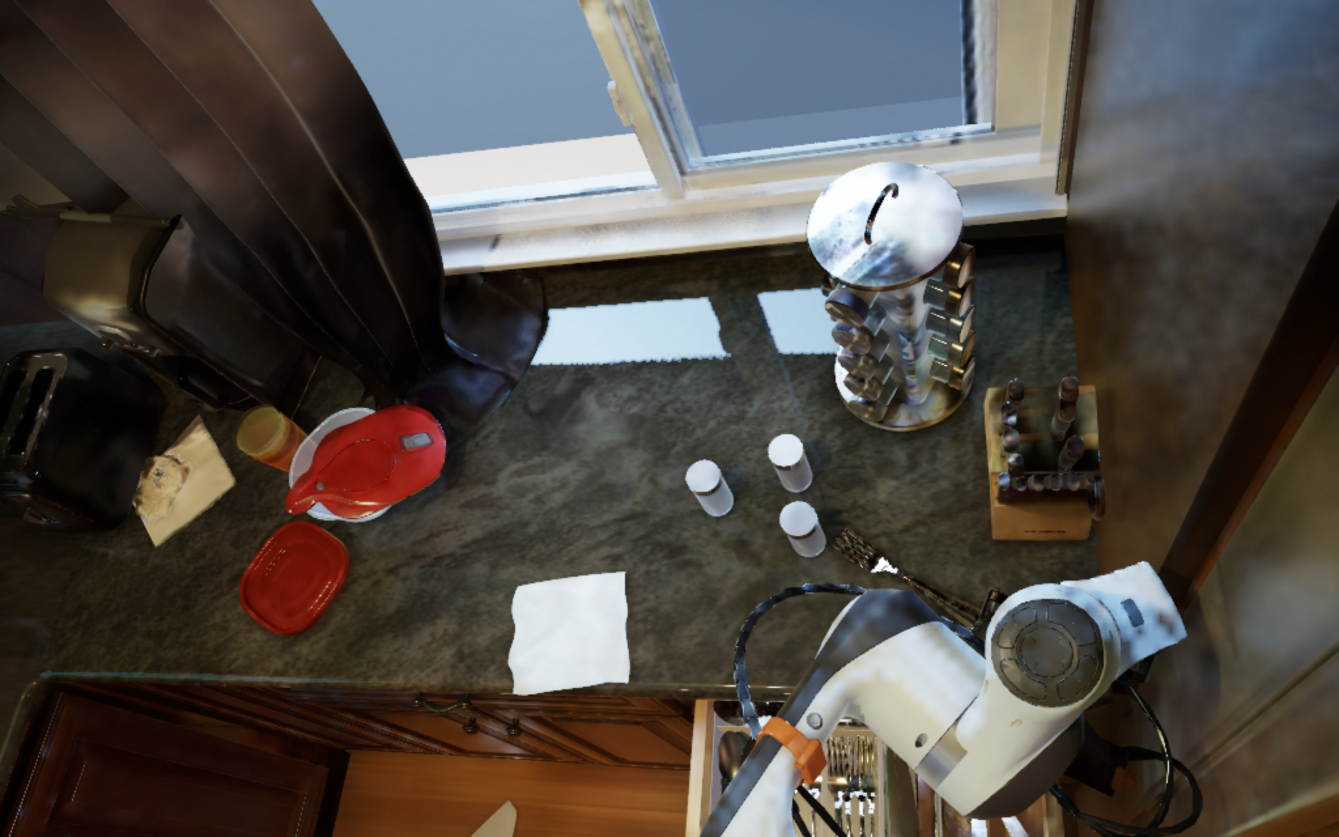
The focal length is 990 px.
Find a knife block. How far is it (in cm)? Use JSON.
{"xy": [1041, 478], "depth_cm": 98.6}
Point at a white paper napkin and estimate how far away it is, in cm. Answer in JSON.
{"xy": [570, 646], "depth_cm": 128.3}
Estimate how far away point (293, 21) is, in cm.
104.1
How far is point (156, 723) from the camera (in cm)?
171.8
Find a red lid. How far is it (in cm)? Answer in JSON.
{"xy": [304, 572], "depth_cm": 144.2}
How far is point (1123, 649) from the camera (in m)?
0.747
